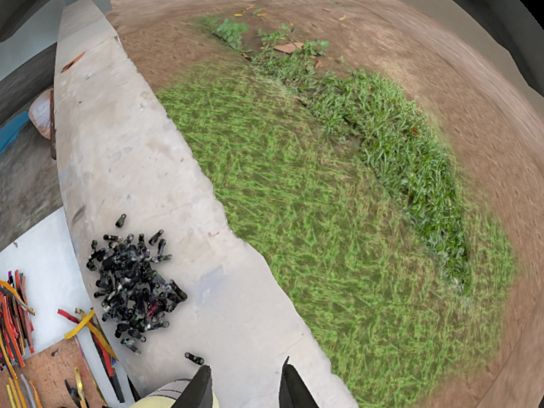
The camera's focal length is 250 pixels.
Relative to the end effector, the wooden board at pixel (67, 356) falls on the left.
The left/right displacement of the point at (71, 347) relative to the tool tip is 293 millimetres left.
The lateral correction needed for the point at (128, 240) is to the left.
